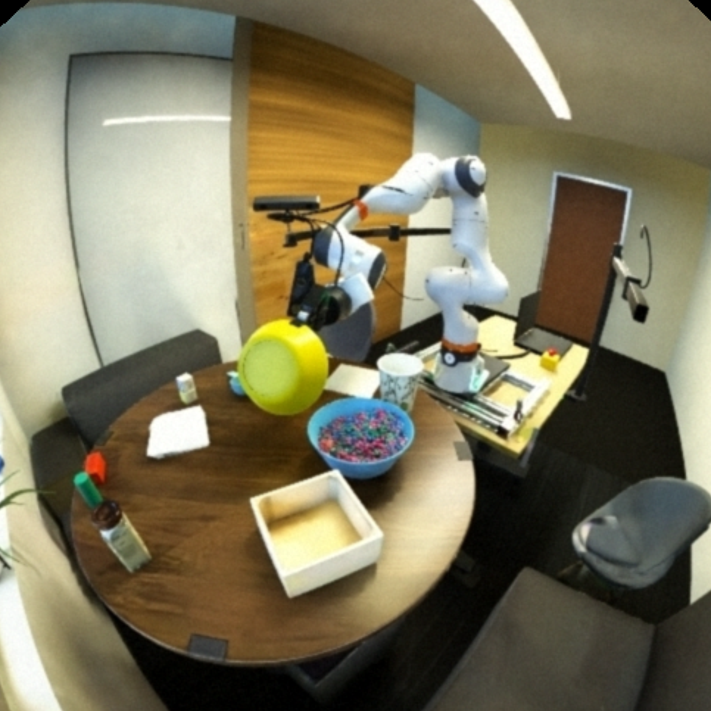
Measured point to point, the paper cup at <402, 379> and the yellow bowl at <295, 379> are 19.7 cm apart.
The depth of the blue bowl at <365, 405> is 64.4 cm.
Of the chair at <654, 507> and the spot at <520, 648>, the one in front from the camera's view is the spot at <520, 648>.
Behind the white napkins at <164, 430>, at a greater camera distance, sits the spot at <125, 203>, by 81.8 cm.
